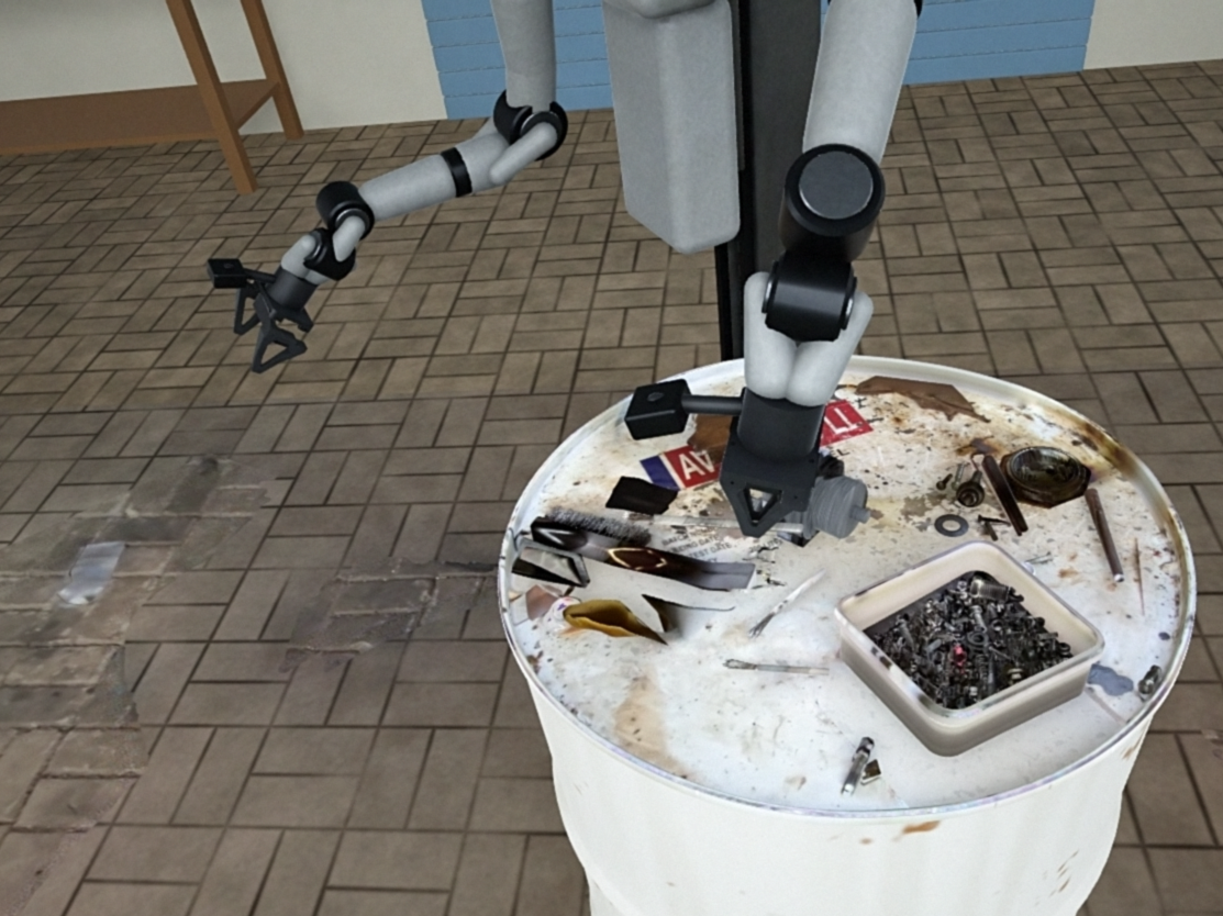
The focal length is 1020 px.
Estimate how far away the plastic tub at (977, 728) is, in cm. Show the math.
True size ≈ 15.7 cm
Opposite edges: (870, 690), (1061, 597)
Size in pixels = √((1061 − 870)² + (690 − 597)²) = 212 px
Depth = focal length × true size ÷ size in pixels = 1020 × 15.7 ÷ 212 = 75.5 cm
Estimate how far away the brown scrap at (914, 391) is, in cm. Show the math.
True size ≈ 11.5 cm
Opposite edges: (867, 379), (973, 407)
Size in pixels = √((973 − 867)² + (407 − 379)²) = 110 px
Depth = focal length × true size ÷ size in pixels = 1020 × 11.5 ÷ 110 = 106.6 cm
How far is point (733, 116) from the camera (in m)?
1.184
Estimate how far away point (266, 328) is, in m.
1.367
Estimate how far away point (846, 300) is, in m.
0.662
